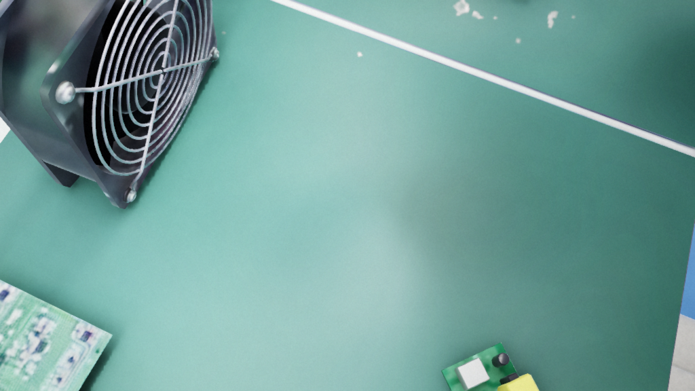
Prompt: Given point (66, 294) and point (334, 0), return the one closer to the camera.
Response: Point (66, 294)

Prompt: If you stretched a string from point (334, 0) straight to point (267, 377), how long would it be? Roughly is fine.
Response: 10 inches

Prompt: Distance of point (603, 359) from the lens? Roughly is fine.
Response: 13 inches

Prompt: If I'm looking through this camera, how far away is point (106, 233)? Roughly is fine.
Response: 13 inches

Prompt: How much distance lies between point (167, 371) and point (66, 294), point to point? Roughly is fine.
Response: 3 inches

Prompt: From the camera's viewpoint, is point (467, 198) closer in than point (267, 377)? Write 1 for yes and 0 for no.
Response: 0

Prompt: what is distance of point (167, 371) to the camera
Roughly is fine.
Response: 12 inches

